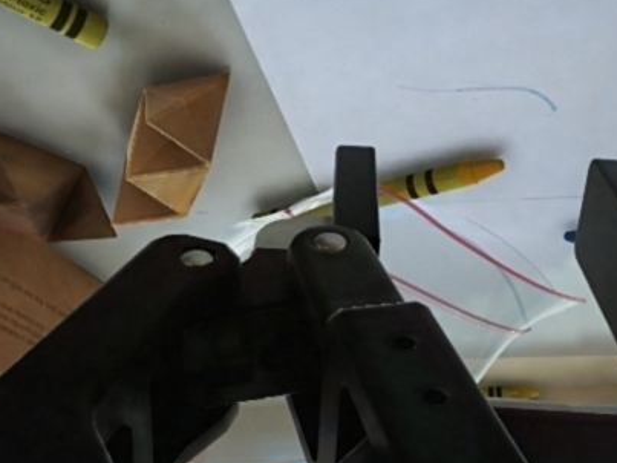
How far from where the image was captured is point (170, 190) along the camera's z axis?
249mm

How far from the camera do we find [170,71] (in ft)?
0.769

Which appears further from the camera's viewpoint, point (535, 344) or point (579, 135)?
point (535, 344)

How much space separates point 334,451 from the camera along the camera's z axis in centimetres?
10.4

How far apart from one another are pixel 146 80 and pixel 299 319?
5.46 inches

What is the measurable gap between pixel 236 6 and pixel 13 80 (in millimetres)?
76

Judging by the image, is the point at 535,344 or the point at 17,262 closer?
the point at 17,262

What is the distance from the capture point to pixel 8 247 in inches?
12.32

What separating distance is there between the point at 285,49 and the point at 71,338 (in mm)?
136

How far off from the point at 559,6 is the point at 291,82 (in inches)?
2.86

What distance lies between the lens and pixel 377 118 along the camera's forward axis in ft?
0.807

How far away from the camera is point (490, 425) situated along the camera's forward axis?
8.4 cm

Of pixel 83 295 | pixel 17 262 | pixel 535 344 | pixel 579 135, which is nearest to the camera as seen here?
pixel 579 135

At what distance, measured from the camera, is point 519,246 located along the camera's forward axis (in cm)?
31.2

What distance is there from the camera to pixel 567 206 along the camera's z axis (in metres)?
0.284

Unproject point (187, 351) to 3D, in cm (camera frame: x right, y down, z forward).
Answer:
(-1.6, 1.6, 11.6)

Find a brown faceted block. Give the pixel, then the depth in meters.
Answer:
(169, 163), 0.239 meters

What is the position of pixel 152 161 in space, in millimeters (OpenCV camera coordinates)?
(-44, -20, 241)
